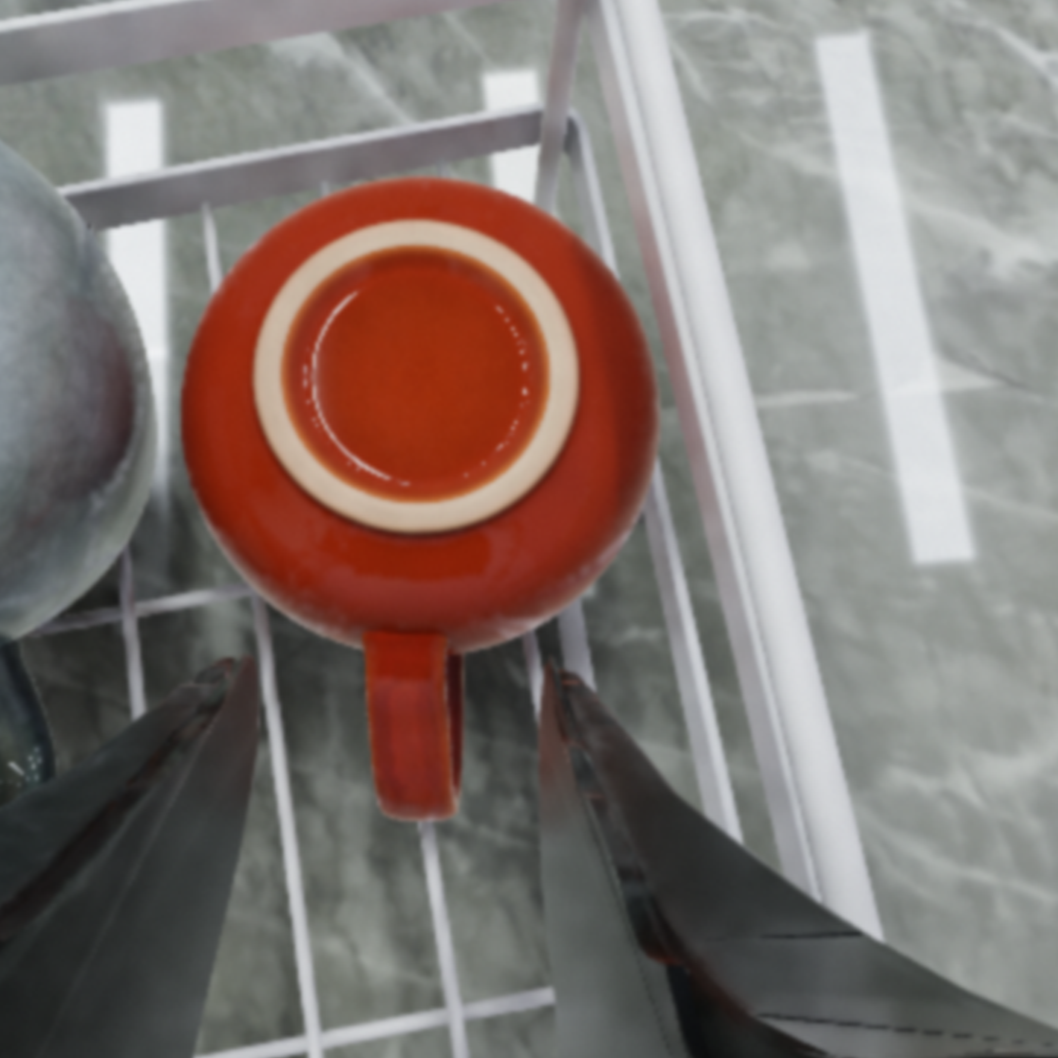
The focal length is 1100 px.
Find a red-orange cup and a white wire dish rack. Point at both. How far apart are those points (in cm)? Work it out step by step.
Red-orange cup: pixel (387, 477), depth ≈ 16.8 cm
White wire dish rack: pixel (781, 667), depth ≈ 12.0 cm
Offset in the image plane ≈ 4.9 cm
Depth offset = 16.8 - 12.0 = 4.8 cm
Total distance = sqrt(offset in the image plane^2 + depth offset^2) = sqrt(4.9^2 + 4.8^2) = 6.9 cm
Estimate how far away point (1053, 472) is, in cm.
27.0
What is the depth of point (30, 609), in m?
0.179
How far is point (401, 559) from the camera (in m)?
0.167
